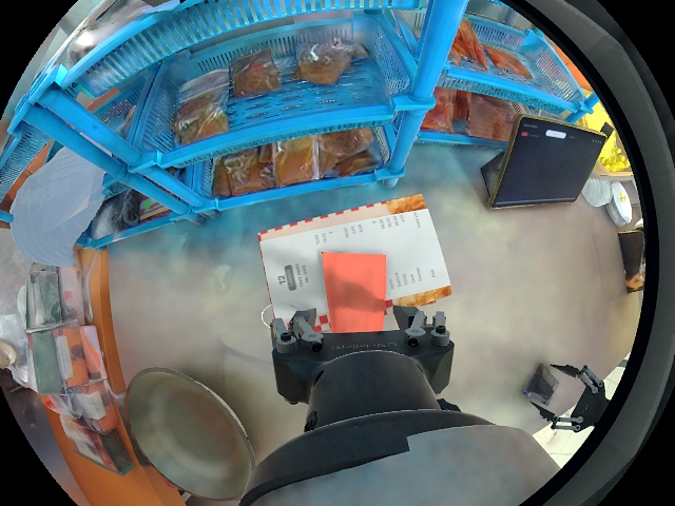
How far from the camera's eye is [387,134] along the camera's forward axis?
1.054 feet

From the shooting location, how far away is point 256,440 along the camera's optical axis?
0.995 ft

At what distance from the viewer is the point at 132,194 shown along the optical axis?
32.3 cm

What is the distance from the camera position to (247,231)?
1.186 feet

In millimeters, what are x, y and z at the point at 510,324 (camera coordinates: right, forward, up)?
(279, 323, -114)

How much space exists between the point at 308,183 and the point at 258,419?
0.356 meters

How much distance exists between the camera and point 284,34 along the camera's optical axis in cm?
22.8

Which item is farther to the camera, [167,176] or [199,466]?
[199,466]

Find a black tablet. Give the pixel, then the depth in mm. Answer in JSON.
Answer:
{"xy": [565, 166], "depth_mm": 279}

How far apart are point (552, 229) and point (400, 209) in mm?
353

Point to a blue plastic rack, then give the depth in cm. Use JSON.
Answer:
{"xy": [359, 116], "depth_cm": 19.0}

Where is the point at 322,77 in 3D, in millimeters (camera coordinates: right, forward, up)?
(-17, 236, 201)

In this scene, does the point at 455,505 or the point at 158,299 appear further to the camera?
the point at 158,299

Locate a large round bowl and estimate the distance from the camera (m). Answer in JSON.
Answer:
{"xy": [180, 420], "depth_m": 0.306}

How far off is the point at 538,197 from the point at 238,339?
1.809ft

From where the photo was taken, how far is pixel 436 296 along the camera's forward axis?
0.763 feet

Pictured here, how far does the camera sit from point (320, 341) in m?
0.116

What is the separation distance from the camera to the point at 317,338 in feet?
0.381

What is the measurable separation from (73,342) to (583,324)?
997mm

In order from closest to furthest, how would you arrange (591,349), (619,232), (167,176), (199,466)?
(167,176) → (199,466) → (591,349) → (619,232)
